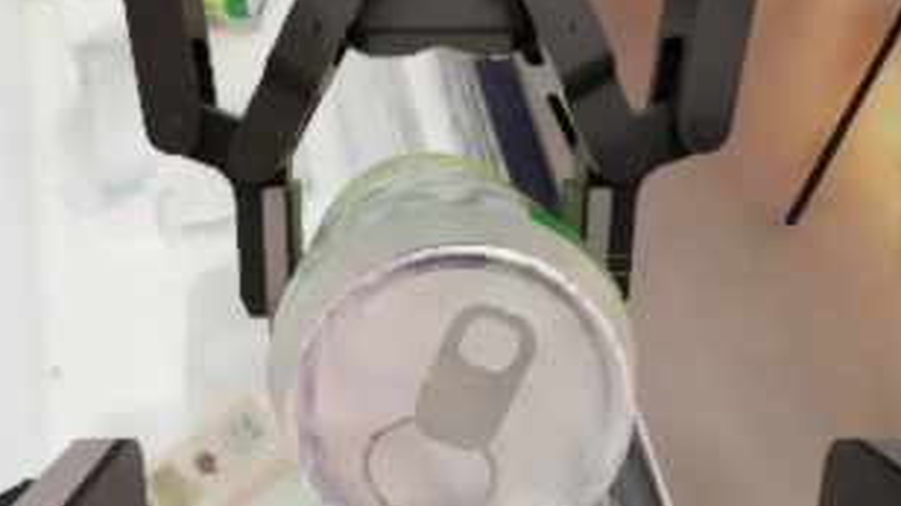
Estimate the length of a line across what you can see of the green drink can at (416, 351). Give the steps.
Real size ≈ 6.1 cm
Edge pixels: (287, 286), (625, 456)
Size in the image = √((625 − 287)² + (456 − 286)²) = 378 px
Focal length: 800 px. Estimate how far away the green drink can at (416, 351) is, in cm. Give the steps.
Depth = focal length × real size / size in the image = 800 × 6.1 / 378 = 12.9 cm
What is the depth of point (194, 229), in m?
0.688
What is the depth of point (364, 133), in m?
0.653
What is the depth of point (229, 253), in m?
0.681
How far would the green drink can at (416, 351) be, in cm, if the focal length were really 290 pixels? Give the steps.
Depth = focal length × real size / size in the image = 290 × 6.1 / 378 = 4.7 cm
